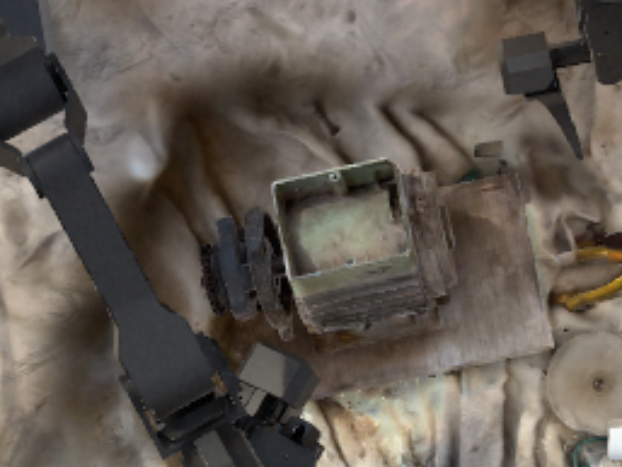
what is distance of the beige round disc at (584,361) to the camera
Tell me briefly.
Looking through the camera, the beige round disc at (584,361) is about 3.37 meters away.
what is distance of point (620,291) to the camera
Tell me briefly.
Looking through the camera, point (620,291) is about 3.40 meters away.
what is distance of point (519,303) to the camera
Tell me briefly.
Looking through the camera, point (519,303) is about 3.38 meters away.
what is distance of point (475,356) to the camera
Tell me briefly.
Looking through the camera, point (475,356) is about 3.37 meters away.
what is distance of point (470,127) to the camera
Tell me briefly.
Looking through the camera, point (470,127) is about 3.45 meters away.
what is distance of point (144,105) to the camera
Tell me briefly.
Looking through the camera, point (144,105) is about 3.49 meters away.
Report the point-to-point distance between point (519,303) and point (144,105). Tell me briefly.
The 3D distance between point (519,303) and point (144,105) comes to 0.38 meters.
